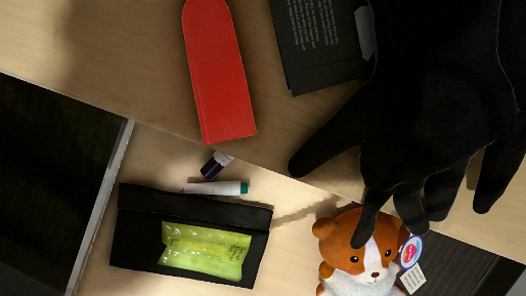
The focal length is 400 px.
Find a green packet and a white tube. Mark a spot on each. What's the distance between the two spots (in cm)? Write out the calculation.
Green packet: pixel (182, 253), depth ≈ 44.6 cm
White tube: pixel (220, 186), depth ≈ 42.0 cm
Gap in the image plane ≈ 8.6 cm
Depth gap = 44.6 − 42.0 = 2.6 cm
Total distance = √(gap in the image plane² + depth gap²) = √(8.6² + 2.6²) = 9.0 cm
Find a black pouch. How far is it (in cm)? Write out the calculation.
Position in the image: (142, 247)
Edge pixels: (115, 224), (265, 248)
Apparent size = √((265 − 115)² + (248 − 224)²) = 152 px
Actual size ≈ 16.9 cm
Distance from the camera = focal length × actual size / apparent size = 400 × 16.9 / 152 = 44.5 cm
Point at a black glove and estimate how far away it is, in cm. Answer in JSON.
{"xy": [444, 60], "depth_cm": 27.8}
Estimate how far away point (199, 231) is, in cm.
43.7
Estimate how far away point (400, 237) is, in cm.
42.0
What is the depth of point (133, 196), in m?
0.42
